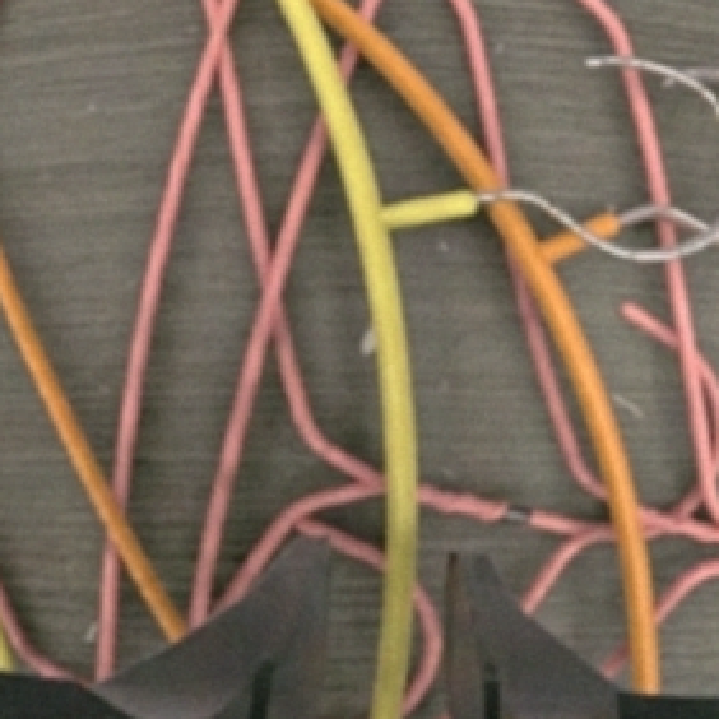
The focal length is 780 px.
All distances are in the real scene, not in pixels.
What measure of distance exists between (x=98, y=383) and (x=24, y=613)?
6.5 cm

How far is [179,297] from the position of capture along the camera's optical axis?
0.19 m

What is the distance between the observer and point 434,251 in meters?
0.19

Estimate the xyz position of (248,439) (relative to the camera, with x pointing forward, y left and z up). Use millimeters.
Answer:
(188, 27, -19)

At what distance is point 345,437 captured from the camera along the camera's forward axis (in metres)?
0.19

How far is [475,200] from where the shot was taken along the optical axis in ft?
0.53

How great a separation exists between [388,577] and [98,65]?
0.489 ft

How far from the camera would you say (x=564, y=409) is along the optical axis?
0.18 meters

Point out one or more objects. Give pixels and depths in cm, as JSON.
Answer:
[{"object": "thin pink wire hanger", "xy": [281, 335], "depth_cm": 18.0}]

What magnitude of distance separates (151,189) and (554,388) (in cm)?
11.1

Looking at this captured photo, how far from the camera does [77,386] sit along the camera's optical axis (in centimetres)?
18.9

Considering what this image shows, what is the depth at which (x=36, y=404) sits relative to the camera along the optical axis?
189mm

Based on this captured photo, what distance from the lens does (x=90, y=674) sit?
187 mm

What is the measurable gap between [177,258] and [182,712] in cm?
14.4

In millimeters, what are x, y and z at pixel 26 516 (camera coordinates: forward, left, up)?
(188, 87, -39)
